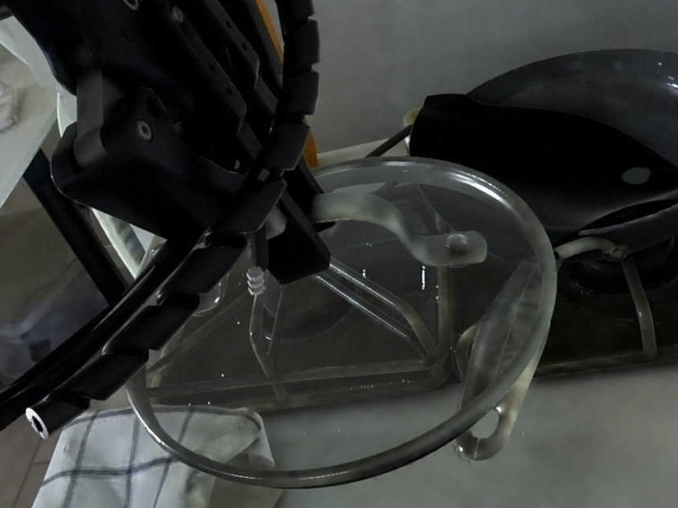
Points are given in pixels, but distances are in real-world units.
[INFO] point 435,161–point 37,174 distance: 1.472 metres
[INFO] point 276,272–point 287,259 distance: 0.008 metres
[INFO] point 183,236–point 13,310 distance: 1.685 metres
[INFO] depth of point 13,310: 1.752 metres
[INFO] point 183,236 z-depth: 0.224 metres
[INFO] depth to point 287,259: 0.272 metres
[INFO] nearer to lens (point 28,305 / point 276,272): point 276,272
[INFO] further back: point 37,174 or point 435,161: point 37,174
